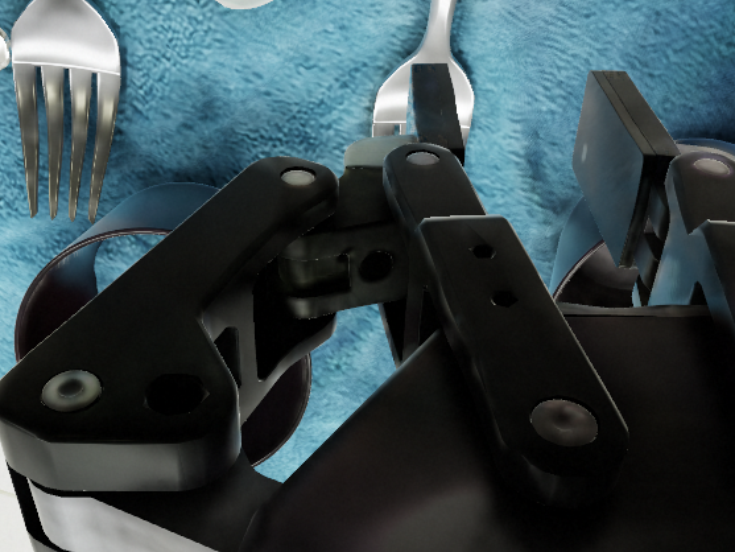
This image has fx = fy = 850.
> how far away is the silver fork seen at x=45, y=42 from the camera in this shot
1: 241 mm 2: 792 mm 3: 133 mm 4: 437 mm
1
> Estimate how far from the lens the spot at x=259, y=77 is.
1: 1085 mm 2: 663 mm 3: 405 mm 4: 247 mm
4
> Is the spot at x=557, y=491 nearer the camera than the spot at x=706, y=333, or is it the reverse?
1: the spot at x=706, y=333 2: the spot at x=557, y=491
2
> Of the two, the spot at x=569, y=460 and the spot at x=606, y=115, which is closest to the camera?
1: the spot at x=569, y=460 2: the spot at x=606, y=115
1
